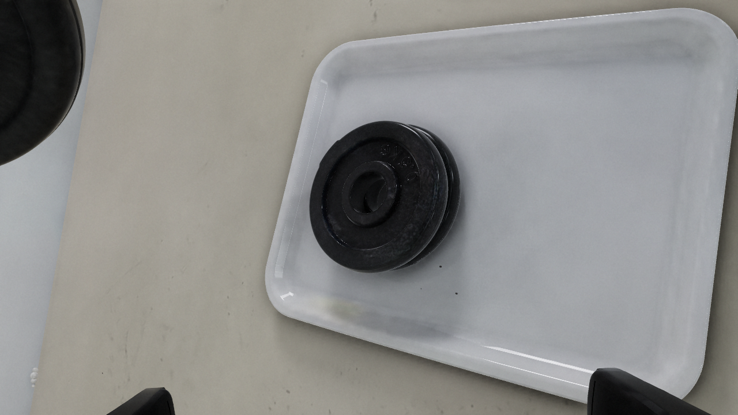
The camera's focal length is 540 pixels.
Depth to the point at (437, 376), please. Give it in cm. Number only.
30.8
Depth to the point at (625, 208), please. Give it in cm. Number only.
27.1
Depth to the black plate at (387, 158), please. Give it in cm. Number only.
32.6
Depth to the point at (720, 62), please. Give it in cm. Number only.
25.5
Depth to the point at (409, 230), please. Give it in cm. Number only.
30.2
